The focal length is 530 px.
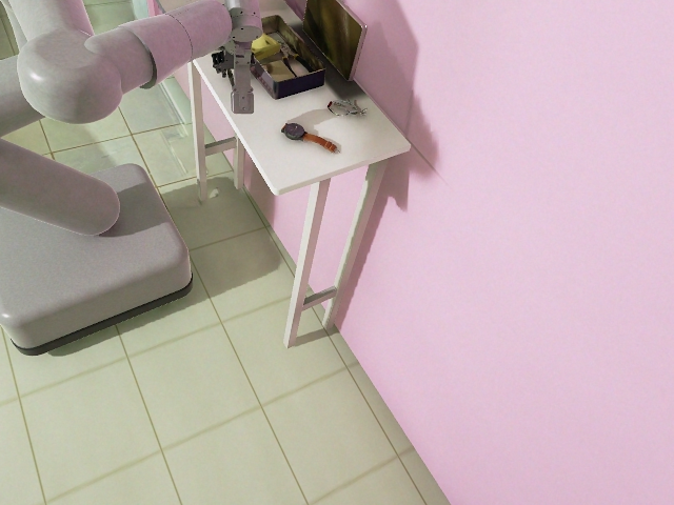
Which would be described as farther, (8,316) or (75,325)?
(75,325)

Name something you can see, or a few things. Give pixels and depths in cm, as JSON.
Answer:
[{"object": "brown strap watch", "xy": [295, 127], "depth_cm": 110.3}, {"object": "rectangular tin lid", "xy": [333, 34], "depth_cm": 123.1}]

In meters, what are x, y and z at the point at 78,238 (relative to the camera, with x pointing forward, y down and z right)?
(1.647, -0.045, -0.809)

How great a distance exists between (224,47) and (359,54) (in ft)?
1.045

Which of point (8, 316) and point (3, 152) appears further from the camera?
point (8, 316)

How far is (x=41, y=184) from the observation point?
4.522ft

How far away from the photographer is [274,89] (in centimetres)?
115.0

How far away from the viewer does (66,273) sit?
1572 mm

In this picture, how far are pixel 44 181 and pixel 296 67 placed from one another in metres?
0.732

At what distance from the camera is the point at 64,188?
144.0 centimetres

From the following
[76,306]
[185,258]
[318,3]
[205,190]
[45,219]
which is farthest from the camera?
[205,190]

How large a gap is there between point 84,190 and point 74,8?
0.854 meters

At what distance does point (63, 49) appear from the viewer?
0.676 meters

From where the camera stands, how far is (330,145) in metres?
1.099

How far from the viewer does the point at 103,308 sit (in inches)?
64.56

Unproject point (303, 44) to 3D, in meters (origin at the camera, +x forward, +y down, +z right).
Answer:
(1.236, -0.489, -0.078)

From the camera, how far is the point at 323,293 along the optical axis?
1.676 meters

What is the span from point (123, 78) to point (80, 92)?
0.069 metres
